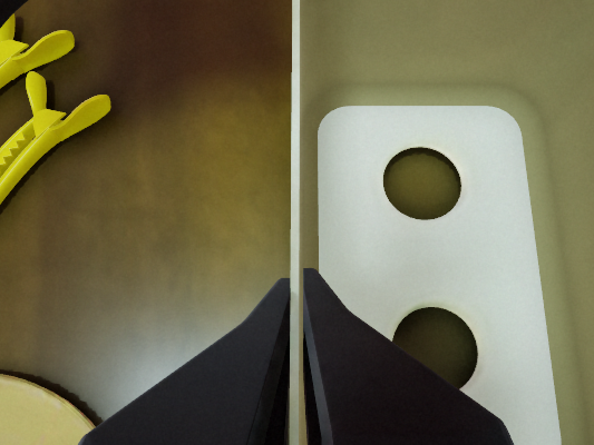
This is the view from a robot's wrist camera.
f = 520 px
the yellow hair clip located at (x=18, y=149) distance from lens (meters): 0.24
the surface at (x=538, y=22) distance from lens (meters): 0.18
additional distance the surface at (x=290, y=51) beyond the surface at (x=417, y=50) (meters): 0.05
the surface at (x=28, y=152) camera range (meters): 0.23
